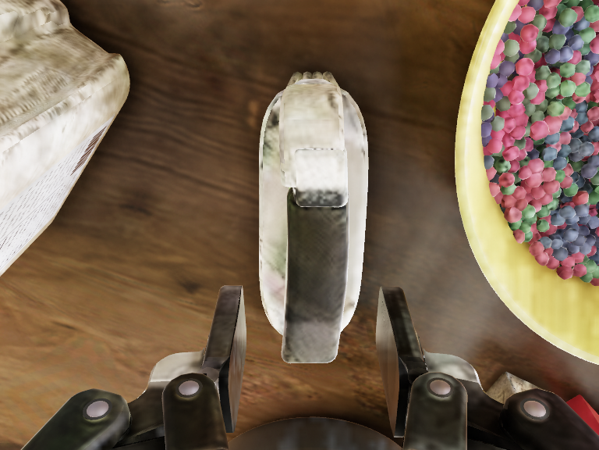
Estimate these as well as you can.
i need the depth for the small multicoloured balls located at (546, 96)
approximately 0.191 m

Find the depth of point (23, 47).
approximately 0.172 m

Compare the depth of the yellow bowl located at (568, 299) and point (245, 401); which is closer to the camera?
the yellow bowl located at (568, 299)

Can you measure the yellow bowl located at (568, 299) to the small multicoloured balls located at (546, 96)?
approximately 0.072 m

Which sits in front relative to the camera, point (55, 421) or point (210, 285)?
point (55, 421)

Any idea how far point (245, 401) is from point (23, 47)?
approximately 0.190 m

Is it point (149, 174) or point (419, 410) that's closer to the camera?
point (419, 410)

